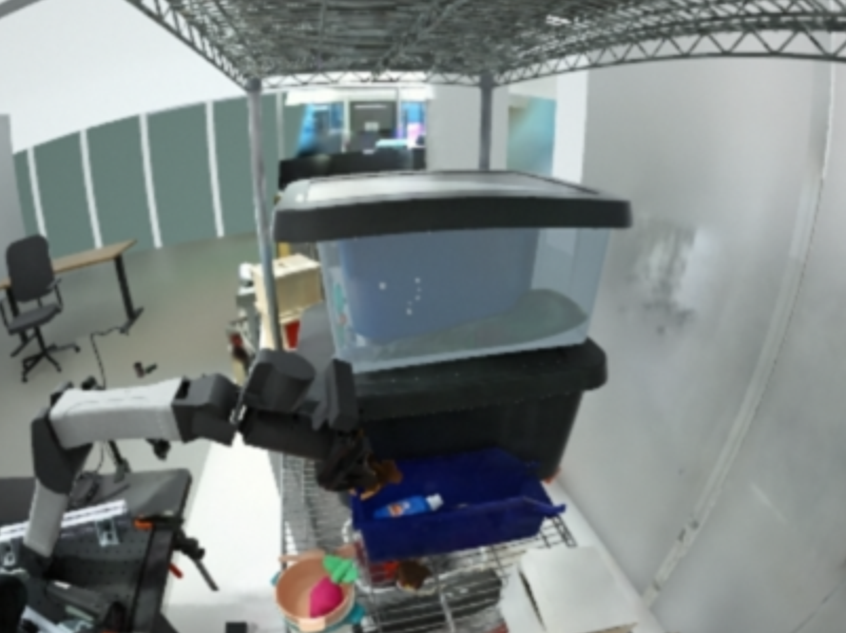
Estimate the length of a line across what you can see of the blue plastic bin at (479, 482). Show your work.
True size ≈ 17.0 cm
Edge pixels: (450, 455), (463, 550)
Size in the image = sqrt((463 - 450)^2 + (550 - 455)^2) = 96 px
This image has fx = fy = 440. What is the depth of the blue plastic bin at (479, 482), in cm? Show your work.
Distance from the camera = focal length * true size / size in the image = 440 * 17.0 / 96 = 77.9 cm
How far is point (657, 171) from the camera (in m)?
1.063
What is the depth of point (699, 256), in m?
0.992
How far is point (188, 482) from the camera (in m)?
0.835
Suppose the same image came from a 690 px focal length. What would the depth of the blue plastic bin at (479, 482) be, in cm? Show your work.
Distance from the camera = focal length * true size / size in the image = 690 * 17.0 / 96 = 122.2 cm
